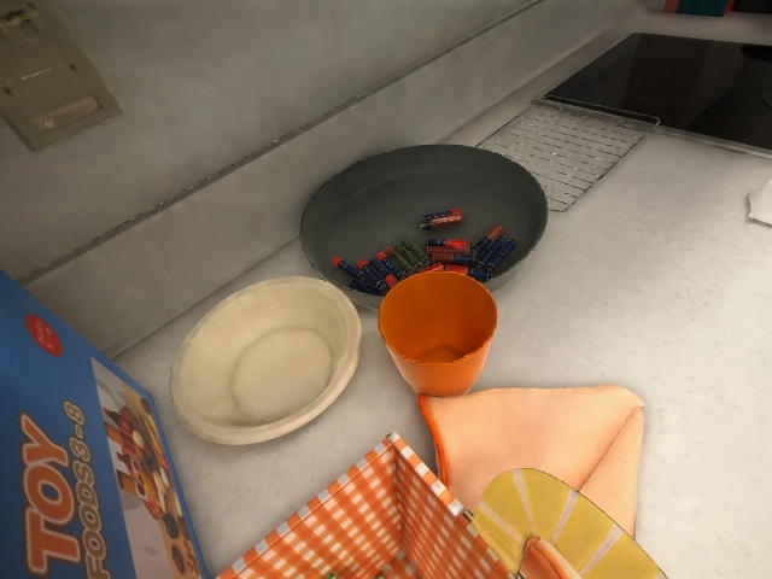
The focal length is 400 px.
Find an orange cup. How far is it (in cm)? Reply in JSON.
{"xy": [449, 350], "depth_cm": 33.7}
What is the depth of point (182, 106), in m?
0.350
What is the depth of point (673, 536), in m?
0.233
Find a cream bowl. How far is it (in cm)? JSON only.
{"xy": [226, 392], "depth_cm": 33.9}
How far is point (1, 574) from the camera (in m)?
0.127
